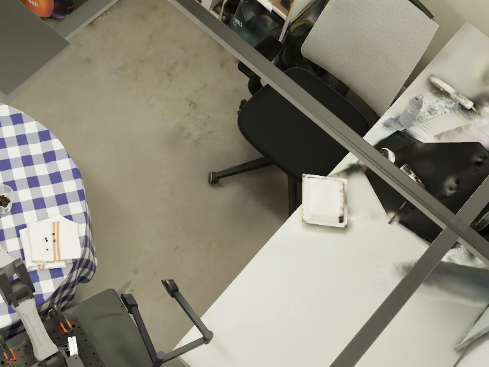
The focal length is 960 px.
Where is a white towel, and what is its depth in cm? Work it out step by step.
Location: (30, 237)
Endpoints: (23, 249), (78, 238)
Span in the image = √((78 − 23)² + (249 − 238)²) = 56 px
True span ≈ 18.9 cm
Depth = focal length × true span / span in the image = 960 × 18.9 / 56 = 324.0 cm
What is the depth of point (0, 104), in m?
3.506
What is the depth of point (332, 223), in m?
3.490
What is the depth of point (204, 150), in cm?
442.5
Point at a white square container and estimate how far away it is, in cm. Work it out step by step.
Location: (330, 197)
Endpoints: (302, 200), (346, 201)
Span in the image = √((346 − 302)² + (201 − 200)²) = 44 px
True span ≈ 16.8 cm
Depth = focal length × true span / span in the image = 960 × 16.8 / 44 = 366.5 cm
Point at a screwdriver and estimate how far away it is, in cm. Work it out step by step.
Location: (444, 87)
Endpoints: (429, 76), (476, 110)
Span in the image = √((476 − 429)² + (110 − 76)²) = 58 px
True span ≈ 23.3 cm
Depth = focal length × true span / span in the image = 960 × 23.3 / 58 = 385.7 cm
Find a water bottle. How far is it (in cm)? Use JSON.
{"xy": [409, 113], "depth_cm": 371.9}
